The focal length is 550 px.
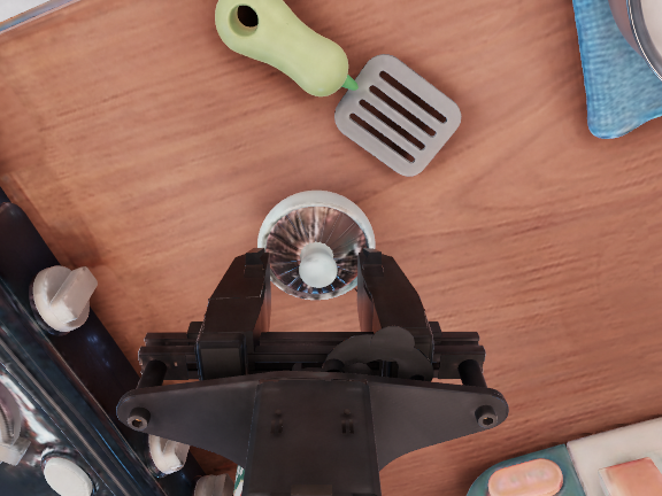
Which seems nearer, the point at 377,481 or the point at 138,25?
the point at 377,481

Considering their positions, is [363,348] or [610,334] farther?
[610,334]

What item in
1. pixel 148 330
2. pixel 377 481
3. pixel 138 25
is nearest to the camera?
pixel 377 481

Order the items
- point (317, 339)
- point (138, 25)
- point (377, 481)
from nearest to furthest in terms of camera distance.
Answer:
1. point (377, 481)
2. point (317, 339)
3. point (138, 25)

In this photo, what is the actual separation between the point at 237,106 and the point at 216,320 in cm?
8.7

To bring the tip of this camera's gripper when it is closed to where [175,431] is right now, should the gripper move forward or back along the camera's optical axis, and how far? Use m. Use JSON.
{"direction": "back", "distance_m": 0.055}

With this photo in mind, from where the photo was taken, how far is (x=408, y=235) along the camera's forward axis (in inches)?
9.17

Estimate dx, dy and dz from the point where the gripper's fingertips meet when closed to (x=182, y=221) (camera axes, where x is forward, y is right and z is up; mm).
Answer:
(26, -56, 22)

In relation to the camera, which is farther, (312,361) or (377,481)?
(312,361)

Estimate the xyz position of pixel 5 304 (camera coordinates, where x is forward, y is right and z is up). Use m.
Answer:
(0.200, -0.120, -0.021)

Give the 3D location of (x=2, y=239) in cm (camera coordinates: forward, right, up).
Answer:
(20.2, -12.2, 0.3)

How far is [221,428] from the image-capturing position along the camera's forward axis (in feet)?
0.48

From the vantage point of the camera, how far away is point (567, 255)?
240 millimetres

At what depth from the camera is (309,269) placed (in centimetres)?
19.2

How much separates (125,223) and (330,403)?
0.14 metres

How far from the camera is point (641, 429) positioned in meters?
0.28

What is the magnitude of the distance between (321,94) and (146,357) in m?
0.10

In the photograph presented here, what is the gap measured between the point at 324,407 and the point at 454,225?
12.3 centimetres

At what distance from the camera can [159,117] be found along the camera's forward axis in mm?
205

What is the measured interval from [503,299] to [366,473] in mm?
156

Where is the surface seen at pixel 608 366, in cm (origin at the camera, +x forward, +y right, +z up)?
(27.3, 13.6, -5.8)

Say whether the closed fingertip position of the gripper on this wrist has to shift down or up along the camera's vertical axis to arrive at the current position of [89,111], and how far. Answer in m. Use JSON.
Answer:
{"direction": "up", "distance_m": 0.062}

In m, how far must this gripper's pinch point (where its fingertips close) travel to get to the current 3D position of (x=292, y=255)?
0.01

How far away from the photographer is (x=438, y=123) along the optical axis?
0.20 metres

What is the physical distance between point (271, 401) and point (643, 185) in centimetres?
17.8

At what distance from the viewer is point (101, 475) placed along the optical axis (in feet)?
0.78

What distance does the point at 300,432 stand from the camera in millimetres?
123
